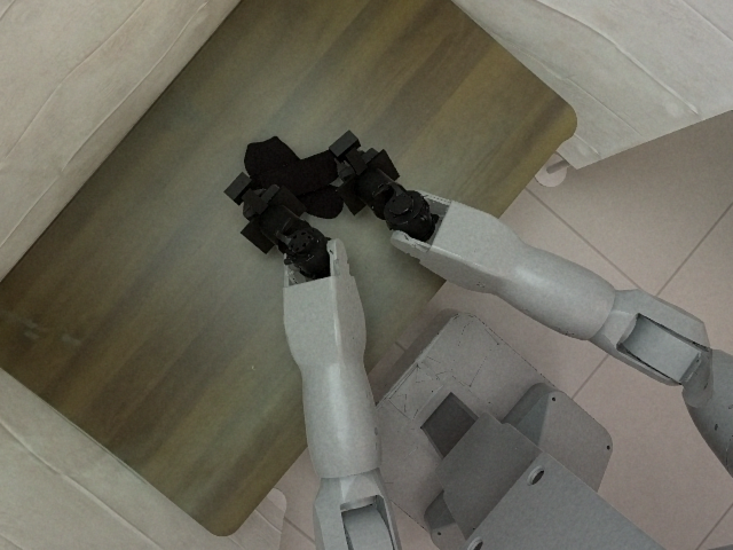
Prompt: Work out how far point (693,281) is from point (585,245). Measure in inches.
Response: 13.9 in.

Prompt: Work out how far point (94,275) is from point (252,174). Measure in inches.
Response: 12.9 in.

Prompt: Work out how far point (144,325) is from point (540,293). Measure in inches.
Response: 26.7 in.

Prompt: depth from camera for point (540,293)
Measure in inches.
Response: 37.4 in.

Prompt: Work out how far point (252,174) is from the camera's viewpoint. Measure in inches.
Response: 45.9 in.

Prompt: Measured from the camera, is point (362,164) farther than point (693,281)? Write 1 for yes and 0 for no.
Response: 0

